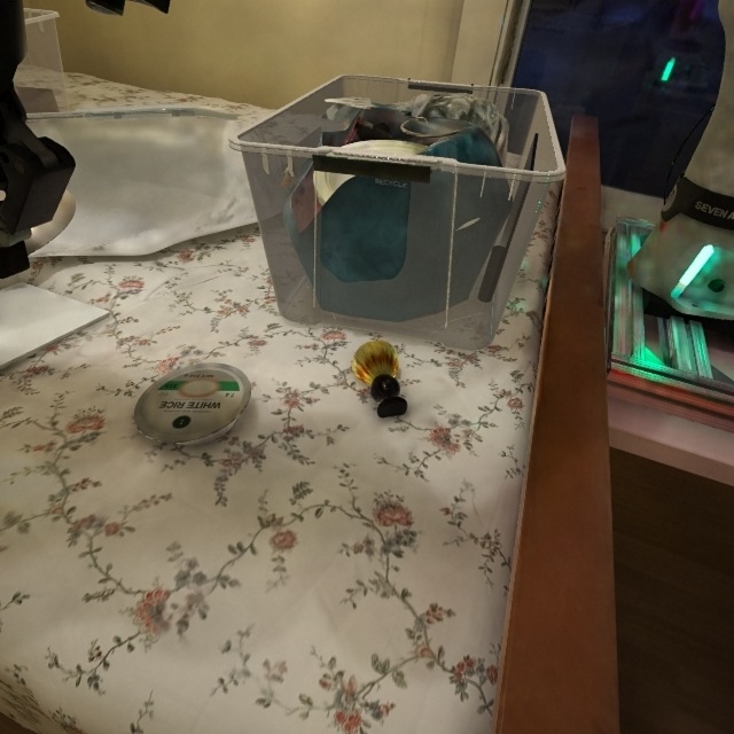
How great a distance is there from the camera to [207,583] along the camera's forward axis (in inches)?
16.54

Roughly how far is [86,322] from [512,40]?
52.81 inches

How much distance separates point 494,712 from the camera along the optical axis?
0.28 metres

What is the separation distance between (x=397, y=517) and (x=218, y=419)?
209 millimetres

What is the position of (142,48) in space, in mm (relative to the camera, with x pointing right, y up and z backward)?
(-836, 1187, -1840)

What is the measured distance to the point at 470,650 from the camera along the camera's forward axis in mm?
402

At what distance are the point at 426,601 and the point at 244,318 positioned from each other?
1.591ft

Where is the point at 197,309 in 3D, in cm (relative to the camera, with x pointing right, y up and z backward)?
(-25.9, 8.9, -75.5)

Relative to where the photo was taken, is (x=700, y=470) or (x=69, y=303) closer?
(x=700, y=470)

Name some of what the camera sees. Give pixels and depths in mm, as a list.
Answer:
- white rice tub (215,392): 548 mm
- shaving brush (367,367): 615 mm
- teal bag (381,207): 593 mm
- storage box lid (95,115): 659 mm
- white board (36,325): 695 mm
- clear plastic tote (462,242): 586 mm

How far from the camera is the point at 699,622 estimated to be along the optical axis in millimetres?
1228

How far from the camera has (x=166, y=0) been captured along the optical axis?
28.4 centimetres

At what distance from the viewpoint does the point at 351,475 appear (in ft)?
1.68

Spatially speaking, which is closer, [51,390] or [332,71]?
[51,390]

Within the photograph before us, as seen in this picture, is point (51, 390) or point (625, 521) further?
point (625, 521)

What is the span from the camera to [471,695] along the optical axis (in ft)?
1.25

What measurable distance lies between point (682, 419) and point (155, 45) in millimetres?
2093

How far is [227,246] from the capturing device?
909mm
